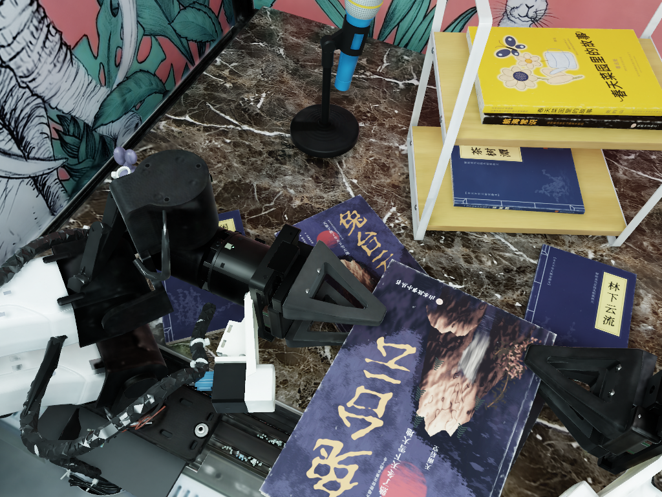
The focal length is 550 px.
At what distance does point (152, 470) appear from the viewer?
610 millimetres

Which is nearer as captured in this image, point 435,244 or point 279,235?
point 279,235

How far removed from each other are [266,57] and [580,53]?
0.56 meters

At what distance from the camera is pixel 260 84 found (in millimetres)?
979

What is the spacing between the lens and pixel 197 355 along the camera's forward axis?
44.2 cm

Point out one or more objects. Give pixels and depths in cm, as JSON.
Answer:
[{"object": "black book", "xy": [642, 124], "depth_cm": 62.9}, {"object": "yellow book", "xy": [550, 83], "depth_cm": 63.9}, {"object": "wooden shelf", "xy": [456, 63], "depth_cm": 69.7}, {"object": "black microphone stand", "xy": [327, 131], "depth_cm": 88.5}]

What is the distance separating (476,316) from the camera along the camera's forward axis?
17.49 inches

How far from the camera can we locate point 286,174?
863 mm

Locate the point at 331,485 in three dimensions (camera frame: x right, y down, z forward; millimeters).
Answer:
(0, 160, 374)

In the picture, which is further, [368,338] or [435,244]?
[435,244]

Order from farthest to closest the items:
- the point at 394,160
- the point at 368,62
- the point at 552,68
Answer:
1. the point at 368,62
2. the point at 394,160
3. the point at 552,68

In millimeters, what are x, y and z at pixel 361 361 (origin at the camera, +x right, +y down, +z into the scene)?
(23, 86, 422)

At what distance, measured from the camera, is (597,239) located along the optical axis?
31.66 inches

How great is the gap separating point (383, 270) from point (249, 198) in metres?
0.24

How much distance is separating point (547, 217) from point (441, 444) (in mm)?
485

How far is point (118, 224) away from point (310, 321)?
177 mm

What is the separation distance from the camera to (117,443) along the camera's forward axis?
62.5 cm

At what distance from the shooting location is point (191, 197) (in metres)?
0.40
